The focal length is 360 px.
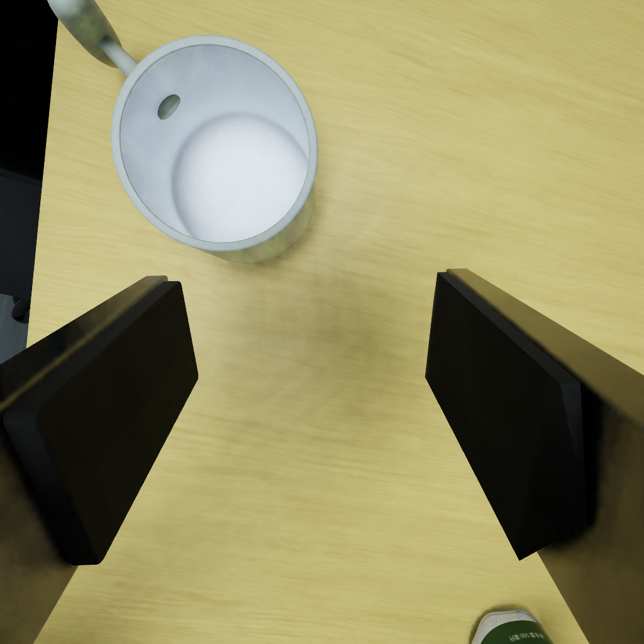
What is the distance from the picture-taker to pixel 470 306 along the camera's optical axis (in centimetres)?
5.5

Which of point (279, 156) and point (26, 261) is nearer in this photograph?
point (279, 156)

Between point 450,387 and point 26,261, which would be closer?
point 450,387

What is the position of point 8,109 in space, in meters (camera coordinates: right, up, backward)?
(-0.224, 0.152, -0.256)

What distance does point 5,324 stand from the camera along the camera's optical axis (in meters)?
0.934

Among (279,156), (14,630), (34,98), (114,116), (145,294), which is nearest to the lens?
(14,630)

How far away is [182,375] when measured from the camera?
7.0cm

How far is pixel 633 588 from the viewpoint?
3.0cm

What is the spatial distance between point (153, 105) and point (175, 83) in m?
0.013

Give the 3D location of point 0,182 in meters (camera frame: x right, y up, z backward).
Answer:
(-0.573, 0.249, -0.641)

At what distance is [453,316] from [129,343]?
0.168 feet

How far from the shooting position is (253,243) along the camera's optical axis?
144mm

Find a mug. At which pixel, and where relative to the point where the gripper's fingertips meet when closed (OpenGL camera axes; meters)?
(241,153), offset (-0.046, 0.103, -0.142)

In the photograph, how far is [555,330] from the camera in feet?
0.149

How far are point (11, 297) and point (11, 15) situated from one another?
0.913 meters

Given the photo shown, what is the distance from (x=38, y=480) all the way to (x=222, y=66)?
17.1 centimetres

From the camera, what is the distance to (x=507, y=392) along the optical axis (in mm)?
45

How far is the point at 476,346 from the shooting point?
0.053 meters
